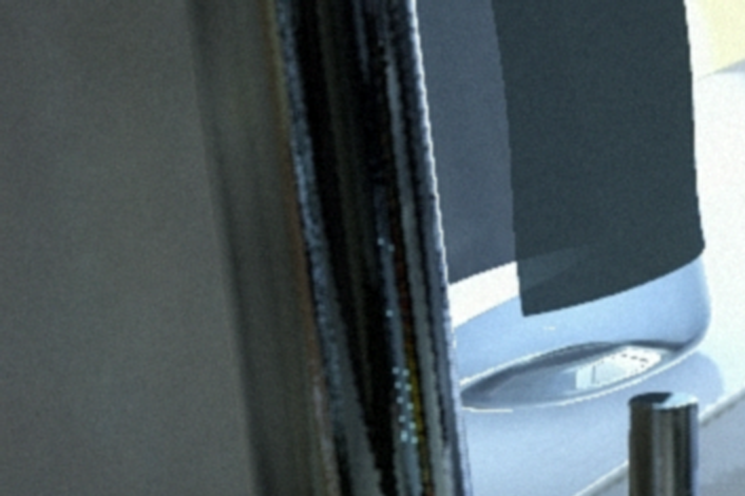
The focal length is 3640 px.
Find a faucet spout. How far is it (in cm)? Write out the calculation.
Location: (290, 243)
Opposite edges: (243, 445), (464, 418)
Size in the image = √((464 - 243)² + (445 - 418)²) = 223 px
Physical size ≈ 2.7 cm
Distance = focal length · physical size / size in the image = 3640 · 2.7 / 223 = 44.1 cm
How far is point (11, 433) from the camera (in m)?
0.524
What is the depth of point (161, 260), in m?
0.562
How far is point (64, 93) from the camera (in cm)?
53.7
